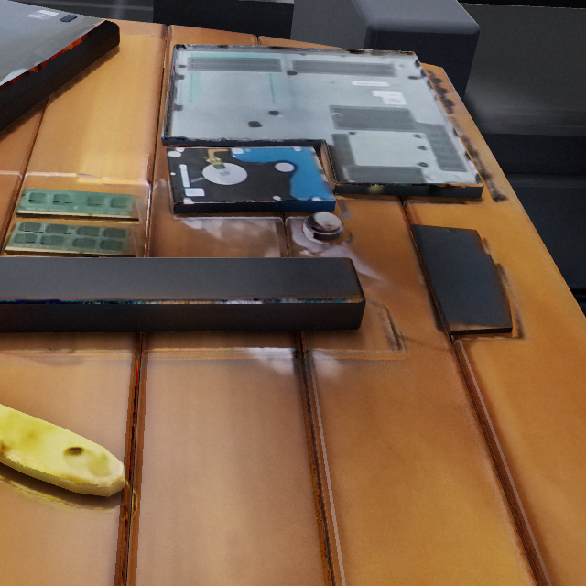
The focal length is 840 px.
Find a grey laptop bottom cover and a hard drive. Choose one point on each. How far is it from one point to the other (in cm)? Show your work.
Grey laptop bottom cover: at (368, 150), depth ≈ 57.5 cm
Hard drive: at (283, 177), depth ≈ 53.3 cm
Difference in the image plane ≈ 6.5 cm
Depth difference = 57.5 - 53.3 = 4.2 cm
Distance = √(difference in the image plane² + depth difference²) = √(6.5² + 4.2²) = 7.7 cm
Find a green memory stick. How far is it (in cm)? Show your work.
Location: (77, 244)
Opposite edges: (11, 237), (133, 242)
Span in the image = √((133 - 11)² + (242 - 237)²) = 122 px
Physical span ≈ 6.8 cm
Distance = focal length · physical span / span in the image = 840 · 6.8 / 122 = 46.8 cm
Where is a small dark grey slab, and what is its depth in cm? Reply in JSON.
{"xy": [484, 296], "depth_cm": 45.3}
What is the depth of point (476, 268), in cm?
47.3
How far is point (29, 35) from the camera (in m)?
0.64
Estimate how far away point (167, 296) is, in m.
0.41
